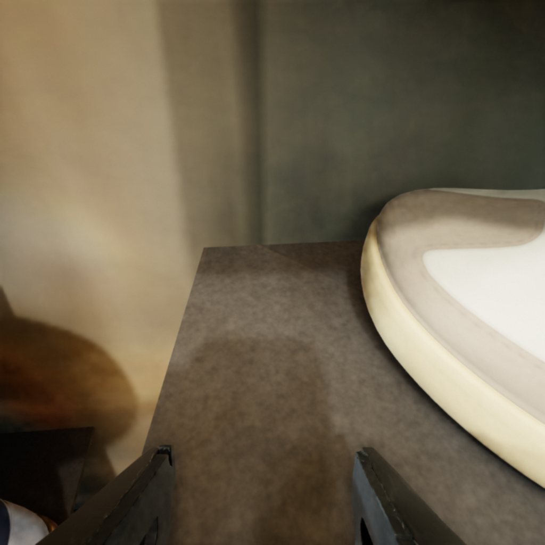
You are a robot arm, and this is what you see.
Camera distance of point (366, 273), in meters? 0.135
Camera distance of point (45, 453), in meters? 0.261
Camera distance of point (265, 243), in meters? 0.179
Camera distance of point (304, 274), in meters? 0.166
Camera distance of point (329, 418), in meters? 0.122
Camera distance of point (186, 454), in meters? 0.113
